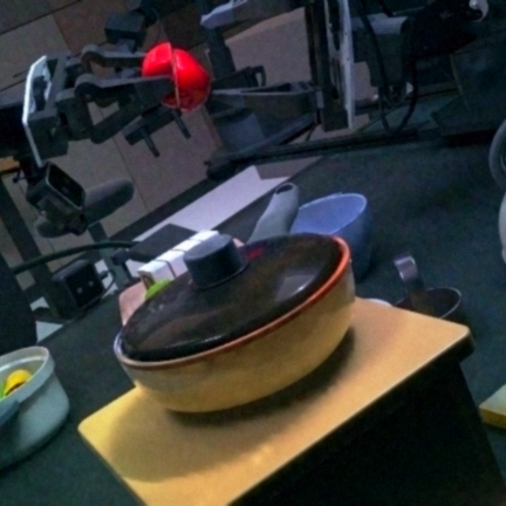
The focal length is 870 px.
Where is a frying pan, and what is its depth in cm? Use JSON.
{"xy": [314, 336], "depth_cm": 37.1}
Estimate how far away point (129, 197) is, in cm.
264.2
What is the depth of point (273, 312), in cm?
36.2
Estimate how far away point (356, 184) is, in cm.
104.8
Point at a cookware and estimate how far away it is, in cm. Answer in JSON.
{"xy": [238, 308], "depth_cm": 37.0}
